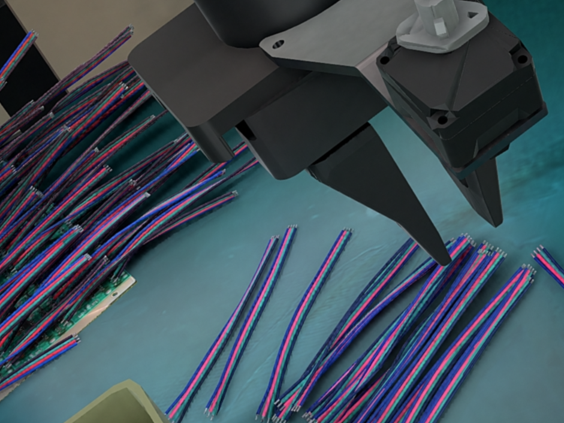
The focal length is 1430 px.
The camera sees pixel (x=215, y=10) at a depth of 14.6 inches.
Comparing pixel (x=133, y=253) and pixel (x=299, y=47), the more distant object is pixel (x=133, y=253).
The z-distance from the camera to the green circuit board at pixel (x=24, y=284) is 25.3 inches.
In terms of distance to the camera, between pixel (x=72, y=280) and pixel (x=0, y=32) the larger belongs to pixel (x=0, y=32).
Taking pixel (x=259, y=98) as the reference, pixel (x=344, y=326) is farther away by 8.2 inches.
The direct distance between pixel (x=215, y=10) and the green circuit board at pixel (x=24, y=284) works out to 11.9 inches.
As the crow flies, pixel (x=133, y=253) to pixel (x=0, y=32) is 21.7 inches.
